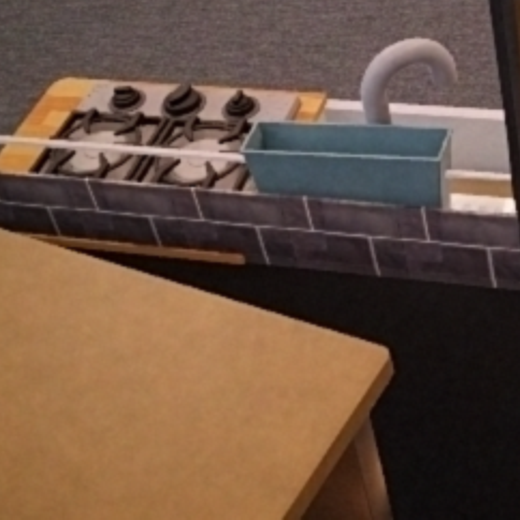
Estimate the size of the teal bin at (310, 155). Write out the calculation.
True span ≈ 21.5 cm
Edge pixels: (243, 155), (451, 168)
Span in the image = √((451 - 243)² + (168 - 155)²) = 208 px
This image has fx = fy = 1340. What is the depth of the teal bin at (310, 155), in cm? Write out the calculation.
Distance = focal length · true span / span in the image = 1340 · 21.5 / 208 = 138.5 cm
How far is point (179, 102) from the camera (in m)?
1.649
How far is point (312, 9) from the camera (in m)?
2.780
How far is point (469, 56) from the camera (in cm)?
257.6
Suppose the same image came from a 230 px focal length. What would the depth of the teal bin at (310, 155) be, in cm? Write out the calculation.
Distance = focal length · true span / span in the image = 230 · 21.5 / 208 = 23.8 cm
